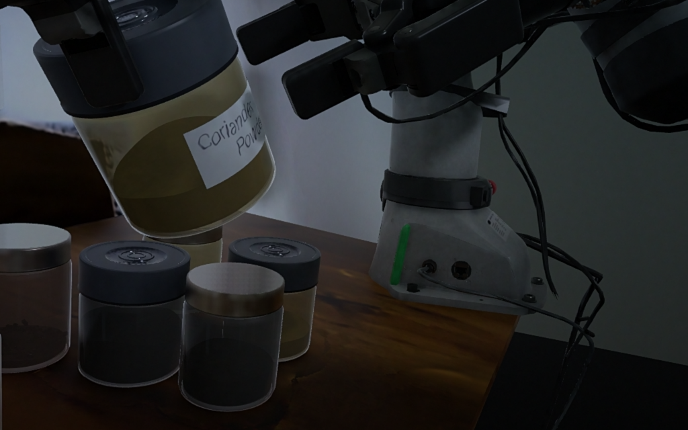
What's the depth of the spot at (x=79, y=56) in this frame? Tell me briefly.
It's about 8.6in away.
Find the depth of the spot at (x=342, y=46). Tell me briefly.
Estimated at 10.2in.
What's the depth to the spot at (x=187, y=30)? Tell me briefly.
Estimated at 9.1in.
Tell me how far into the scene the spot at (x=152, y=244) sits, measured from the camera. Tell me briefly.
About 19.3in.
What's the range from the camera to the spot at (x=66, y=101)? Tell me briefly.
The camera is 9.6in from the spot at (x=66, y=101).
